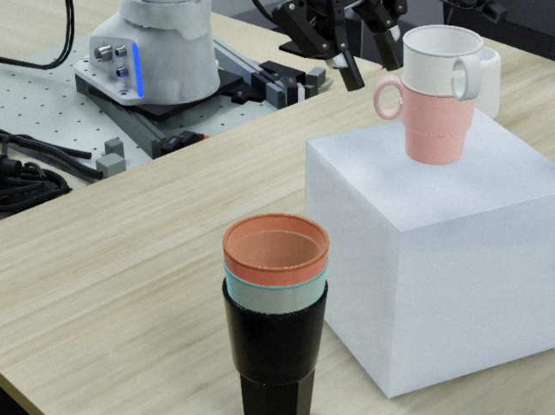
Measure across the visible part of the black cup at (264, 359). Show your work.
Physical span ≈ 6.3 cm
Opposite edges: (232, 359), (317, 361)
Span in pixels = sqrt((317 - 232)^2 + (361 - 359)^2) = 85 px
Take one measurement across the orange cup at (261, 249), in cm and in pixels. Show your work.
Physical span ≈ 7.4 cm
Opposite edges: (223, 249), (328, 249)
Span in pixels = 328 - 223 = 105 px
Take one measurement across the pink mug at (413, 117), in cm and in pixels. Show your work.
Physical span ≈ 7.8 cm
Opposite edges: (374, 104), (465, 136)
Span in pixels = sqrt((465 - 374)^2 + (136 - 104)^2) = 96 px
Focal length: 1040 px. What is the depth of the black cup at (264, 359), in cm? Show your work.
Distance from the camera = focal length * physical span / span in pixels = 1040 * 6.3 / 85 = 77.1 cm
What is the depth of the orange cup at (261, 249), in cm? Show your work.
Distance from the camera = focal length * physical span / span in pixels = 1040 * 7.4 / 105 = 73.3 cm
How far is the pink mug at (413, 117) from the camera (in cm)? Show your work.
Distance from the camera = focal length * physical span / span in pixels = 1040 * 7.8 / 96 = 84.5 cm
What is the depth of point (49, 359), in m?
0.898
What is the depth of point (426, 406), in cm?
84.3
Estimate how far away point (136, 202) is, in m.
1.123
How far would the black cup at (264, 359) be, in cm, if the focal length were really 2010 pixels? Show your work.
Distance from the camera = focal length * physical span / span in pixels = 2010 * 6.3 / 85 = 149.0 cm
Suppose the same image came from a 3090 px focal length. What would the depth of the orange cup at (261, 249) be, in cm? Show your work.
Distance from the camera = focal length * physical span / span in pixels = 3090 * 7.4 / 105 = 217.8 cm
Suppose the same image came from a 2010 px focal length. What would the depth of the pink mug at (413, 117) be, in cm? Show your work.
Distance from the camera = focal length * physical span / span in pixels = 2010 * 7.8 / 96 = 163.3 cm
